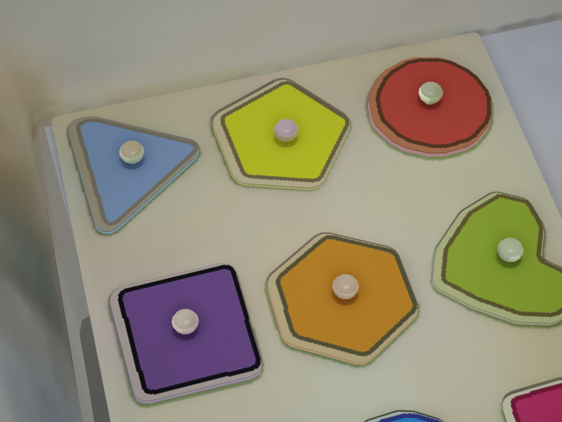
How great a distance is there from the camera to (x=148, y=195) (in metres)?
0.601

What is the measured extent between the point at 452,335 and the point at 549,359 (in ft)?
0.137

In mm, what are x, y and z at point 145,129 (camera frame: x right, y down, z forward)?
(-64, -39, 625)

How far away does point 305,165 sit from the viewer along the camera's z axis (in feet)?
2.001

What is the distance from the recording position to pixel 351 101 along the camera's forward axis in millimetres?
633

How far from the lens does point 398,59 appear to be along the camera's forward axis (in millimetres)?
647

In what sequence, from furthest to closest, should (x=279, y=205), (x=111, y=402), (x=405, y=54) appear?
(x=405, y=54) > (x=279, y=205) > (x=111, y=402)

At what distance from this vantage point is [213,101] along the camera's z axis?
63.3cm

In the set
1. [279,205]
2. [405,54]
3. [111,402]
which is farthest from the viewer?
[405,54]

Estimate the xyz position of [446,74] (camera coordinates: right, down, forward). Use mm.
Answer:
(80, -66, 639)

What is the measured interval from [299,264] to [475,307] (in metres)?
0.079

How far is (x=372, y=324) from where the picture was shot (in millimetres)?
565

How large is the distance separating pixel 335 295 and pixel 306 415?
0.057 m

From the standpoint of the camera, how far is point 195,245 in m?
0.589

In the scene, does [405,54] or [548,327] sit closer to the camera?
[548,327]

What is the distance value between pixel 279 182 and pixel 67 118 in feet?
0.352

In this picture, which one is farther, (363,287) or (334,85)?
(334,85)

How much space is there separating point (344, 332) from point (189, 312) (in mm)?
67

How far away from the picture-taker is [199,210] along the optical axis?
1.966 feet

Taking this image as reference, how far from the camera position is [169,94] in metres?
0.635

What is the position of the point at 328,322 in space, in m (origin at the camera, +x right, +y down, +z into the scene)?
(0.020, 0.048, 0.566)

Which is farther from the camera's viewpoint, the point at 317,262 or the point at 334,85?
the point at 334,85

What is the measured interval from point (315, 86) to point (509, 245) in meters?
0.128
